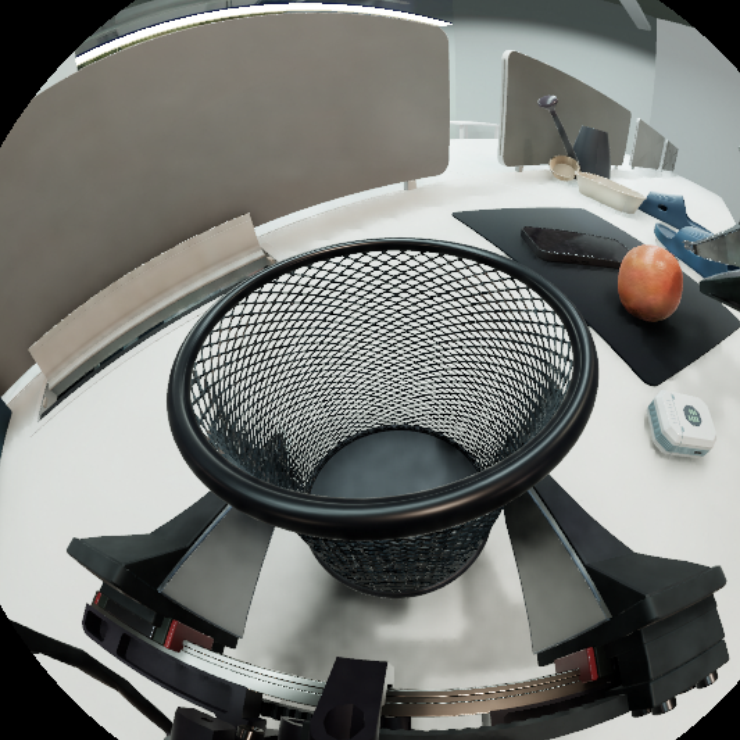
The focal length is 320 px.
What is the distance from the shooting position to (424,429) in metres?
0.15

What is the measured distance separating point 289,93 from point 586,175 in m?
0.68

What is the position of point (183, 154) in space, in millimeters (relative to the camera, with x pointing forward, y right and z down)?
(291, -245, -273)

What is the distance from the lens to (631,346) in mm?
200

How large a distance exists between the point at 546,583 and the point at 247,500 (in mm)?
80

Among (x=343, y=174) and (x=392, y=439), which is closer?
(x=392, y=439)

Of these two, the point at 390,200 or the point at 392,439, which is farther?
the point at 390,200

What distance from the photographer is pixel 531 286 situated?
0.07 metres

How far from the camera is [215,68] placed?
9.24 inches

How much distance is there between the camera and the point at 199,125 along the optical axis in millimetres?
277

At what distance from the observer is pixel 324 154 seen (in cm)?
40.3

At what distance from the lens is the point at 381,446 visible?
15.1cm

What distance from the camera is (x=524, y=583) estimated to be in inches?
2.96

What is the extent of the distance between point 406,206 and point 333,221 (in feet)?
0.40

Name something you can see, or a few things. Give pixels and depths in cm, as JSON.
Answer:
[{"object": "smartphone", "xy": [558, 240], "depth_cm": 31.2}, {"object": "orange red fruit", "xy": [660, 290], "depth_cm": 18.2}, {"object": "black mesh pen holder", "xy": [367, 522], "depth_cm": 3.2}, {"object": "dark watering can", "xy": [594, 157], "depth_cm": 57.0}, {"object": "white case", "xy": [669, 421], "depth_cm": 13.0}]

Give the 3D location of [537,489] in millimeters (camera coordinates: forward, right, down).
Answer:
(76, 47, 34)

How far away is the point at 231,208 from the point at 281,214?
80 mm

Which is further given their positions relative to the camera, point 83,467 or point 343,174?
point 343,174
